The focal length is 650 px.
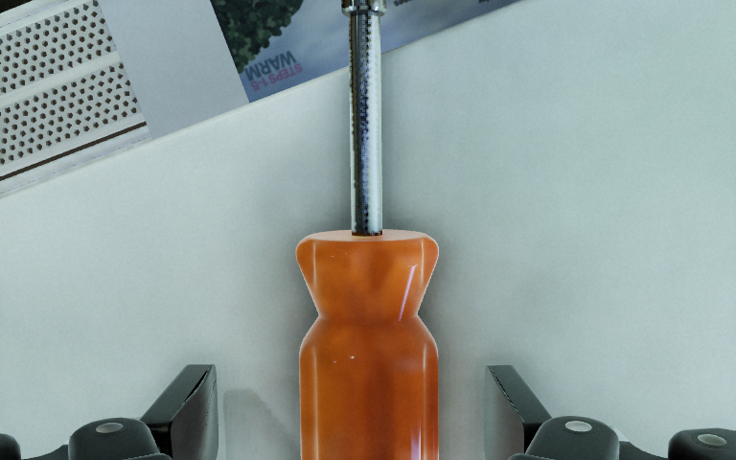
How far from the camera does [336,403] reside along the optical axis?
129 mm

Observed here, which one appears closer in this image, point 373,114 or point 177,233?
point 373,114

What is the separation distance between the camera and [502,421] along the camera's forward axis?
127 millimetres

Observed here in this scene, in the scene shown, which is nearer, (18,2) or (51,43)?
(51,43)

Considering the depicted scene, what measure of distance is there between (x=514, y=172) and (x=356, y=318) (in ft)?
0.173

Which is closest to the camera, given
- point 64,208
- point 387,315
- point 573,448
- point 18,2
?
point 573,448

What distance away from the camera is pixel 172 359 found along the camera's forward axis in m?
0.159

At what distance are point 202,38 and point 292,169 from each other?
189 mm

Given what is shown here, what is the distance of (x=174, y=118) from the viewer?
319 mm

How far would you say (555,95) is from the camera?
151 millimetres

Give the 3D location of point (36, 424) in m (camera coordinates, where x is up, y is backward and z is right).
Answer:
(-0.048, -0.161, -0.082)

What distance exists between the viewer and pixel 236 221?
0.155 meters

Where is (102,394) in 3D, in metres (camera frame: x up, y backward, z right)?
(-0.040, -0.160, -0.065)

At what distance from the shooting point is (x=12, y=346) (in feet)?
0.523

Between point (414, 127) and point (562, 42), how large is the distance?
0.039m

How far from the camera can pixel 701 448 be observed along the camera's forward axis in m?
0.095
